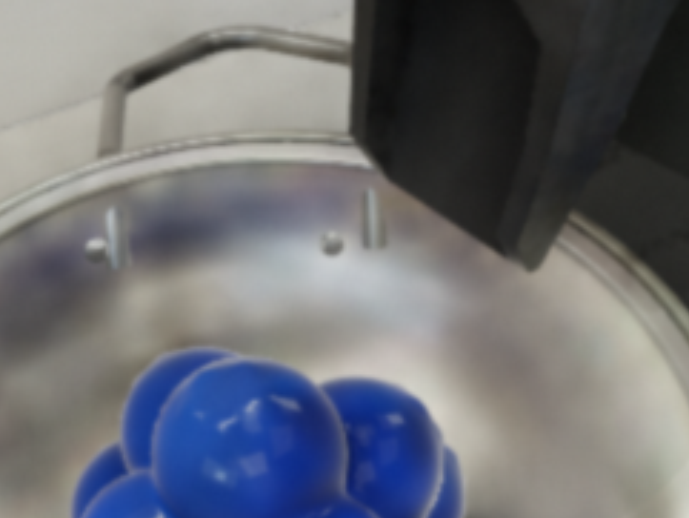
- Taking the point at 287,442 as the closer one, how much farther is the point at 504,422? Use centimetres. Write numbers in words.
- Four centimetres.
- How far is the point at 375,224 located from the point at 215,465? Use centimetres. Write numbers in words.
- Five centimetres.
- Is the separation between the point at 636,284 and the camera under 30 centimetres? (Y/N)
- Y.
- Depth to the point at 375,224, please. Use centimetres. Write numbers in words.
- Sixteen centimetres.
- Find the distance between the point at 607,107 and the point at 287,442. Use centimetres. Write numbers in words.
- Four centimetres.
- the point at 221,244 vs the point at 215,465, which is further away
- The point at 221,244.
